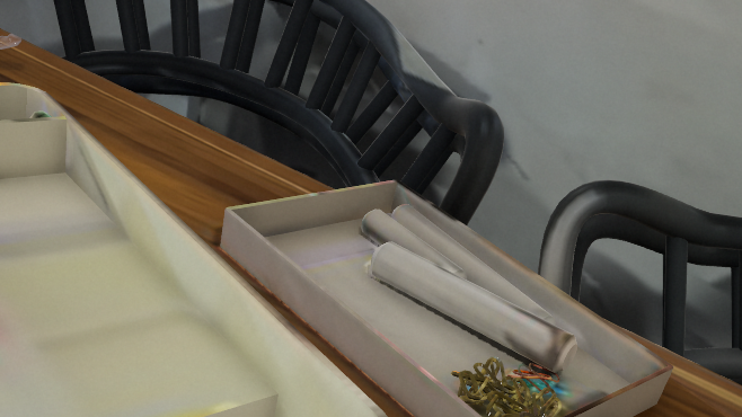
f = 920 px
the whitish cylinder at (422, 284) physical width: 20mm.
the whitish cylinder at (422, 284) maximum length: 115mm.
